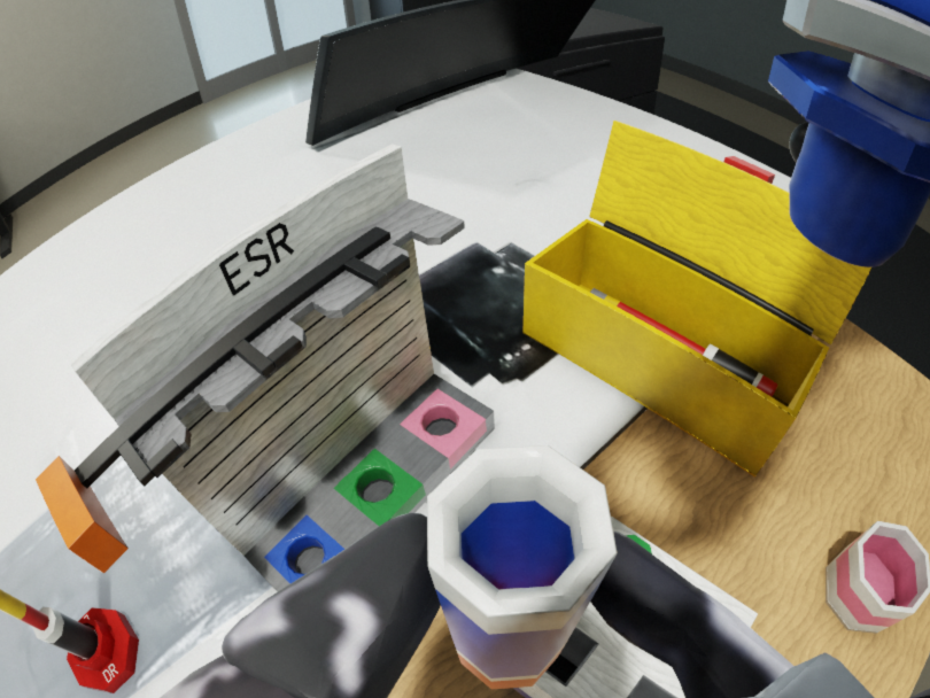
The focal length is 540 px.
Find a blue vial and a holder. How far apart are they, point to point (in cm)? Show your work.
Blue vial: pixel (545, 526), depth ≈ 7.1 cm
Holder: pixel (114, 651), depth ≈ 26.7 cm
Difference in the image plane ≈ 28.8 cm
Depth difference = 26.7 - 7.1 = 19.6 cm
Straight-line distance = sqrt(difference in the image plane^2 + depth difference^2) = sqrt(28.8^2 + 19.6^2) = 34.8 cm
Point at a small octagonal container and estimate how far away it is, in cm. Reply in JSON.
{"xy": [874, 564], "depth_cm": 30.4}
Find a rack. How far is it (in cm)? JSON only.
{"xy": [311, 418], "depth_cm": 29.5}
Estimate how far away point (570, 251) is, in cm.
41.2
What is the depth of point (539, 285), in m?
0.38
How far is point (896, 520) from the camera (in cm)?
32.8
